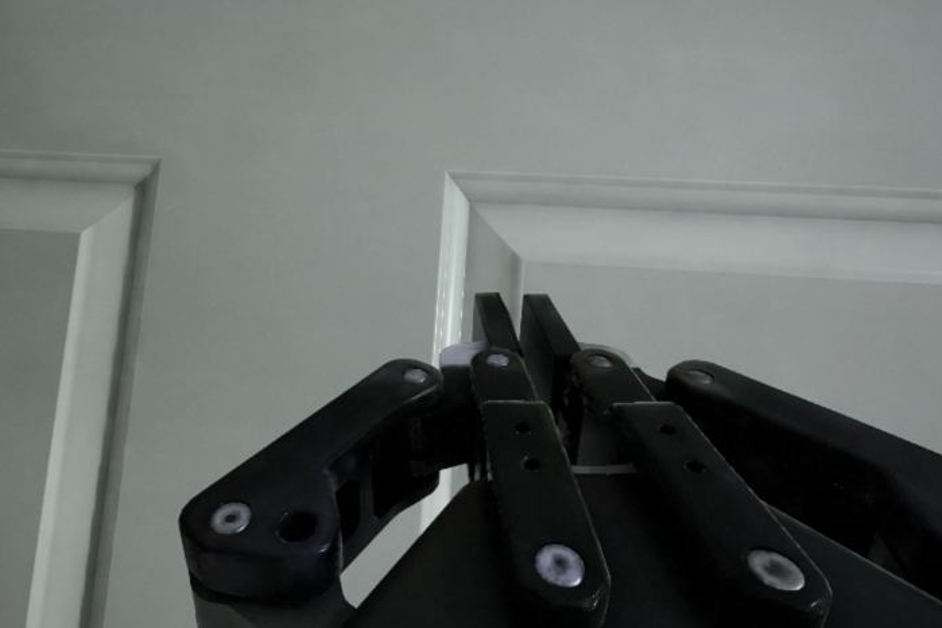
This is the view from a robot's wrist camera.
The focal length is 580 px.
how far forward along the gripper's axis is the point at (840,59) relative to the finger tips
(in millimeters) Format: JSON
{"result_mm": 196}
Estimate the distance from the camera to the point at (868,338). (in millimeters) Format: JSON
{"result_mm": 308}
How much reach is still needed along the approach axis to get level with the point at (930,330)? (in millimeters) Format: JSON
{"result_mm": 124}
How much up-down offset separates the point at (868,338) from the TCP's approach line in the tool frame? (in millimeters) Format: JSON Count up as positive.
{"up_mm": -68}
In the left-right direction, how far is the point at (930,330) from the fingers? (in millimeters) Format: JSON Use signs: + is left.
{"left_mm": -250}
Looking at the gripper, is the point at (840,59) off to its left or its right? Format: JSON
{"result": "right"}
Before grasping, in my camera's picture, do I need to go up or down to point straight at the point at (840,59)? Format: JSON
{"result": "up"}
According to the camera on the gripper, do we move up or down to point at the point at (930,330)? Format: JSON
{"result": "down"}
